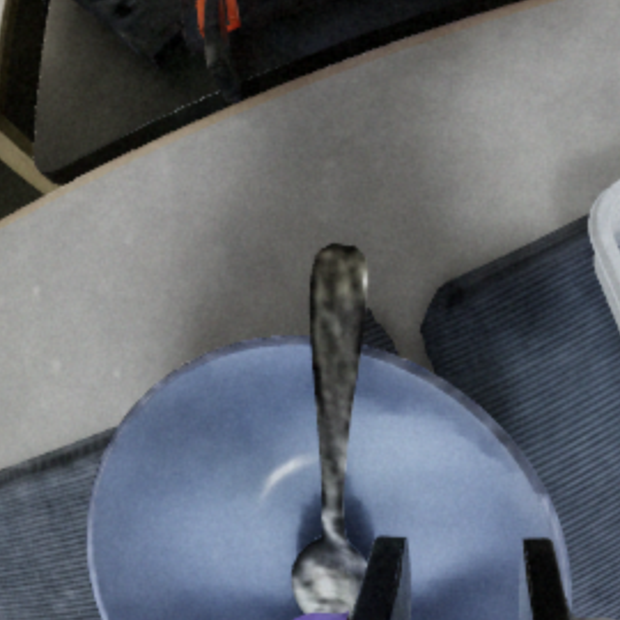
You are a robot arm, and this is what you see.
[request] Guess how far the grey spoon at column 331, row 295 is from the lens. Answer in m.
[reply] 0.153 metres
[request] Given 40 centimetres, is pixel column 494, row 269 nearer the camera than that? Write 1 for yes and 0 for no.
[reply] 1
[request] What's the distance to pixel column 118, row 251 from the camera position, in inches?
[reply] 11.3 inches
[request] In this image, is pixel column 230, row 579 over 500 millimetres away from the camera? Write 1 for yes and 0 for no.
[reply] 0
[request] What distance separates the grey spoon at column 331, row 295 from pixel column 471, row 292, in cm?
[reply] 9.6 centimetres
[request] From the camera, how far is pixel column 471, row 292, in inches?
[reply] 8.9 inches
